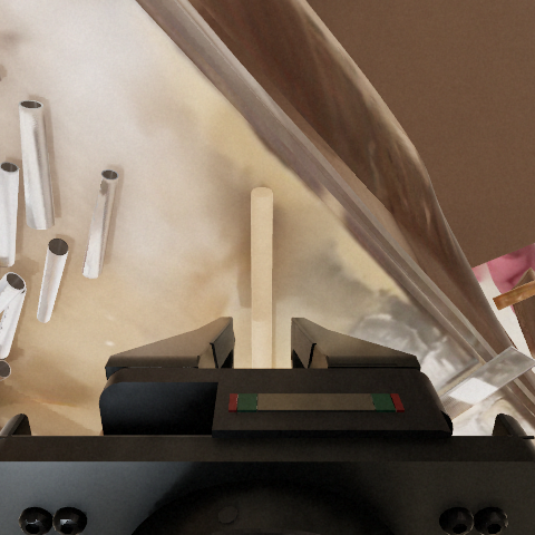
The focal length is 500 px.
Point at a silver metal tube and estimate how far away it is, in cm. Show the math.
Position in the image: (33, 156)
Edge pixels: (28, 100), (41, 229)
Size in the image = sqrt((41 - 28)^2 + (229 - 100)^2) = 130 px
Real size: about 4.2 cm
Distance from the camera = focal length * real size / size in the image = 500 * 4.2 / 130 = 16.2 cm
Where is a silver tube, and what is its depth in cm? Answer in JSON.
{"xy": [100, 233], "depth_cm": 17.3}
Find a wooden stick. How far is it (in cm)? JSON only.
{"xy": [259, 349], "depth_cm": 20.8}
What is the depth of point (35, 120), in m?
0.150
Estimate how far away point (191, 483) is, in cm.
8.7
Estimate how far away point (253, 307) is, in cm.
19.5
